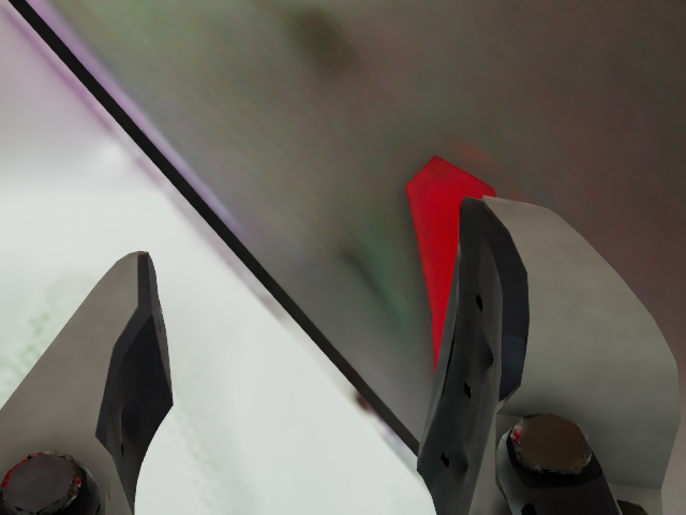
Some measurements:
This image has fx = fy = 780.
In this picture, how far from the camera is the point at (424, 277)?

7.6 in

How much extra distance from the camera does the point at (665, 312) have compared with the point at (144, 132)?

1.5 in

Is the point at (397, 424) set back farther from the camera than the point at (457, 482)?

yes

What's the z-distance of the point at (379, 281) from the camera?

7.6 in

How far into the scene is the point at (426, 263), counting from the camera?

7.6 in

